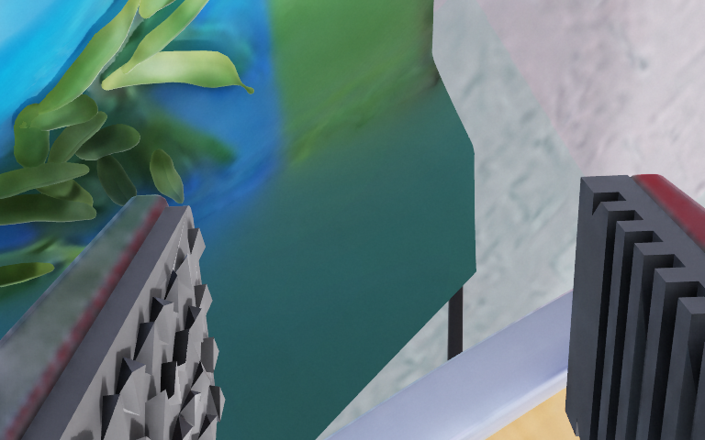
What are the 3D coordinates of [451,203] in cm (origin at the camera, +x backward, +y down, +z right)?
(-33.6, -0.7, 4.2)

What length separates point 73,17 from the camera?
0.211 meters

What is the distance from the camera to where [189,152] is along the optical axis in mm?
249

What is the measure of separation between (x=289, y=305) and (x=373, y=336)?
56 mm

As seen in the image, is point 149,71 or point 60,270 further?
point 60,270

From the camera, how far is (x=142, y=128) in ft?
0.786

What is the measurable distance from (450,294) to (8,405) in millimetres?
339

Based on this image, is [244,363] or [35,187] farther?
[244,363]

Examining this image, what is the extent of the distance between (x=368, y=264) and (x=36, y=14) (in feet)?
0.567

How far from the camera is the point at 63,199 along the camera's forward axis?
239mm

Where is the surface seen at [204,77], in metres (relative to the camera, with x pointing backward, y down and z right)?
(-0.235, -0.043, -0.044)

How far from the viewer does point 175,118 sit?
0.794 feet

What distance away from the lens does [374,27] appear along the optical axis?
269 mm

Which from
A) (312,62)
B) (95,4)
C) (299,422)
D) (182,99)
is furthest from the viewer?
(299,422)

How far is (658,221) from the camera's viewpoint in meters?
0.057

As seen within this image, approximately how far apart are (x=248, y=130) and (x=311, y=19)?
42 millimetres

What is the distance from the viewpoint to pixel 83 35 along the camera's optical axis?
0.217m
